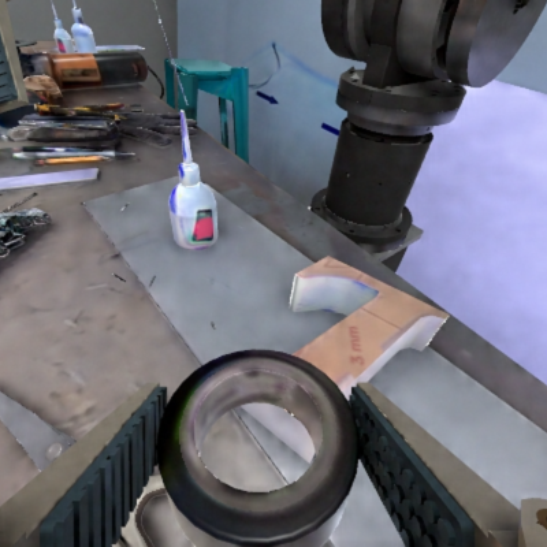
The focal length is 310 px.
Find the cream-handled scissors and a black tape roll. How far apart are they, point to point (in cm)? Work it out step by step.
Cream-handled scissors: pixel (38, 441), depth ~ 16.6 cm
Black tape roll: pixel (260, 521), depth ~ 7.1 cm
Gap across the image ~ 12.4 cm
Depth gap = 16.6 - 7.1 = 9.5 cm
Distance = sqrt(gap across the image**2 + depth gap**2) = sqrt(12.4**2 + 9.5**2) = 15.6 cm
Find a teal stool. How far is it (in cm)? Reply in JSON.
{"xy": [224, 89], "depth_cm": 123.3}
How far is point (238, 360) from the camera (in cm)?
11.2
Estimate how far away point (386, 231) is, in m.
0.381
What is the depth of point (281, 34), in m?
1.458
